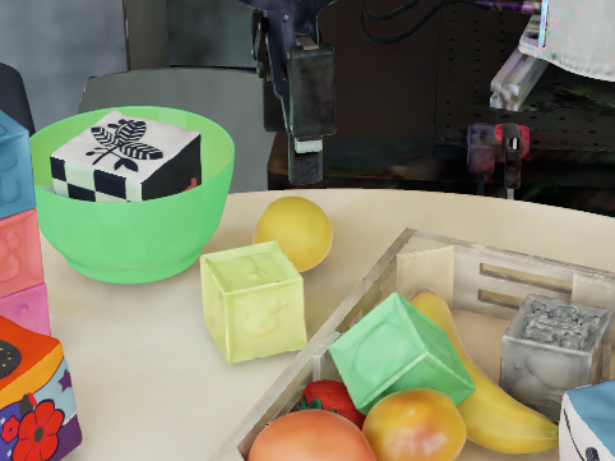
### How far back from the lens is the lime yellow block at (x=263, y=285)? No need to be exact. Tell me briefly.
Depth: 0.98 m.

### How far back from the lens is point (x=488, y=295)? No need to be exact. Tell me briefly.
Depth: 1.07 m.

### How far back from the lens is point (x=29, y=258)? No need to be exact. Tell me briefly.
Depth: 0.98 m.

### How far back from the lens is point (x=551, y=142)? No need to be exact. Tell me briefly.
Depth: 1.34 m.

